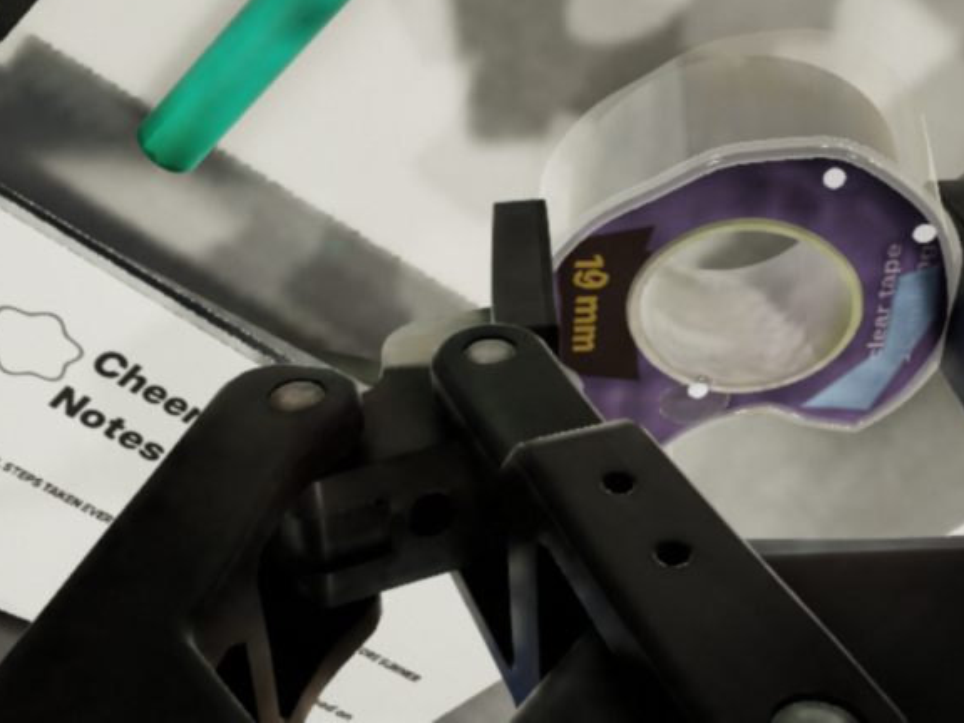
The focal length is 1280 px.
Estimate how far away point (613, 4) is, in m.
0.19
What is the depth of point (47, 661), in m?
0.09
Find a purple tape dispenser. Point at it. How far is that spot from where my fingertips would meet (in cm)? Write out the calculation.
Where the fingertips would meet: at (724, 247), depth ≈ 17.3 cm
Purple tape dispenser: at (646, 332), depth ≈ 16.3 cm
Ahead = object depth − fingertip depth = 16.3 − 17.3 = -1.0 cm
Right of the fingertips ≈ -1.2 cm
Down from the fingertips ≈ 1.1 cm
Distance = √(ahead² + right² + down²) = √((-1.0)² + (-1.2)² + 1.1²) = 1.9 cm
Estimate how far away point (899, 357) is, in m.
0.16
